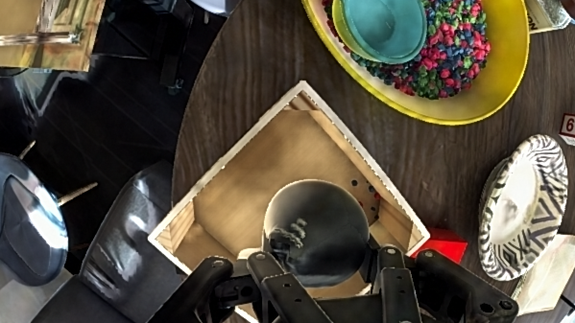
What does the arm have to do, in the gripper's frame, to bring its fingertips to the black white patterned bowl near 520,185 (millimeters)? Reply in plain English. 243 millimetres to the right, 20 millimetres up and 47 millimetres forward, relative to the hand.
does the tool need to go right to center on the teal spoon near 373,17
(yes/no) Yes.
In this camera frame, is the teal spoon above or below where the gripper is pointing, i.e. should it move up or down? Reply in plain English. In the picture, up.
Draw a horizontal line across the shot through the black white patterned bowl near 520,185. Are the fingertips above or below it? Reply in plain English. The fingertips appear below the black white patterned bowl near 520,185 in the shot.
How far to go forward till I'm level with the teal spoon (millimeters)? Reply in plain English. Still 23 millimetres.
